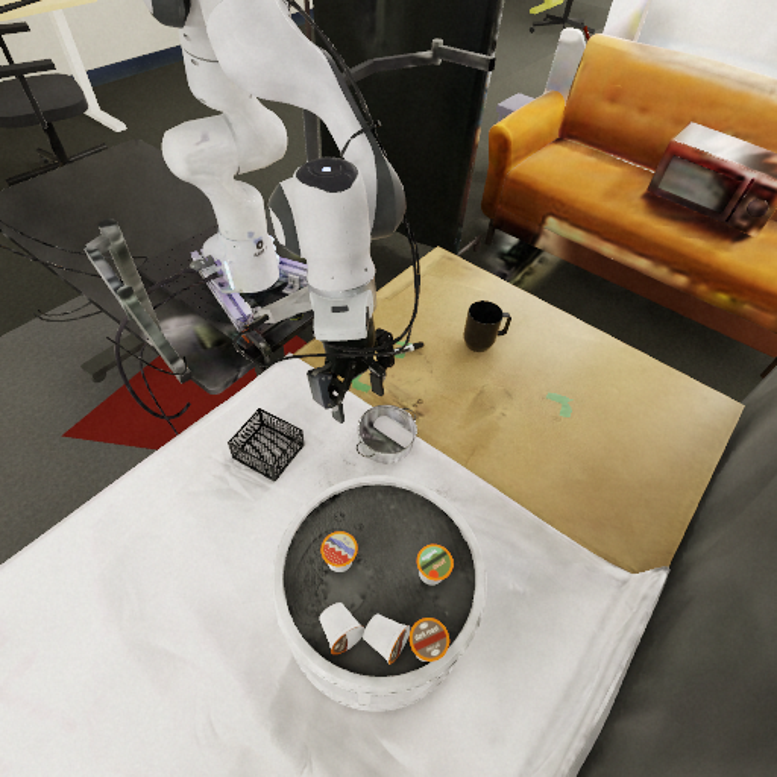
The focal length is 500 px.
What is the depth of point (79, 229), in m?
1.462
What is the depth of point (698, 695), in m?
0.561
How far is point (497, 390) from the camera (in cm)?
117.0
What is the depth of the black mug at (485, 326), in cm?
119.6
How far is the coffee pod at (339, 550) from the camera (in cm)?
66.7
